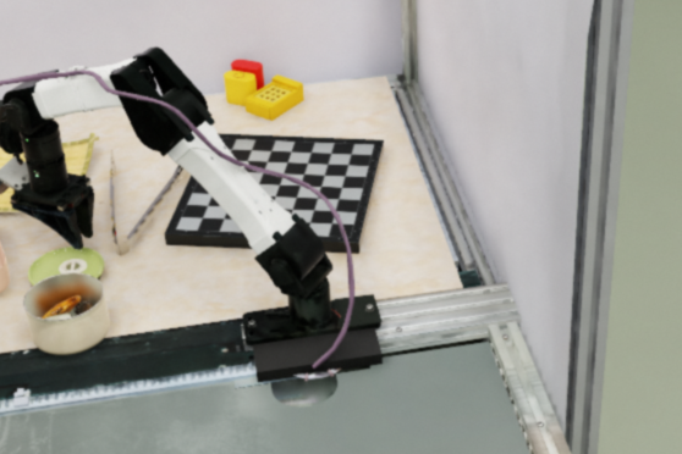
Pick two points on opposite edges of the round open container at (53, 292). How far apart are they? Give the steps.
True span ≈ 11.0 cm
Edge pixels: (28, 321), (106, 306)
Span in pixels = √((106 − 28)² + (321 − 306)²) = 79 px
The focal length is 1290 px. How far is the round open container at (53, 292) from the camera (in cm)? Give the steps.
Depth = focal length × true span ÷ span in pixels = 1290 × 11.0 ÷ 79 = 179.6 cm
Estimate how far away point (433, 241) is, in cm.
212.0
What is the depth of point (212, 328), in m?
1.934
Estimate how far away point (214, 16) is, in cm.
247.9
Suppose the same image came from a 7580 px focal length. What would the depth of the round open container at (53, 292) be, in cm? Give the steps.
Depth = focal length × true span ÷ span in pixels = 7580 × 11.0 ÷ 79 = 1055.4 cm
